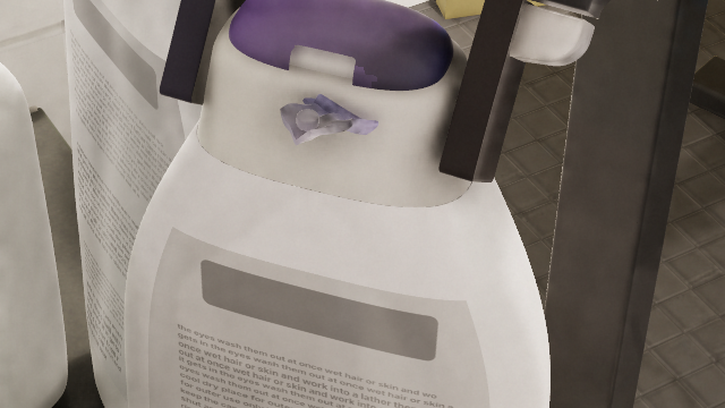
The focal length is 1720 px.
<question>Who is nearer to the camera, the spot at pixel (x=690, y=109) or the spot at pixel (x=662, y=227)?</question>
<answer>spot at pixel (x=662, y=227)</answer>
<question>Between the spot at pixel (x=662, y=227) and the spot at pixel (x=474, y=168), what's the distance (meters)? Just the number.</question>
<answer>1.19</answer>
<question>What distance separates the spot at pixel (x=474, y=168) from the camera (meters)? Just the number.</question>
<answer>0.33</answer>
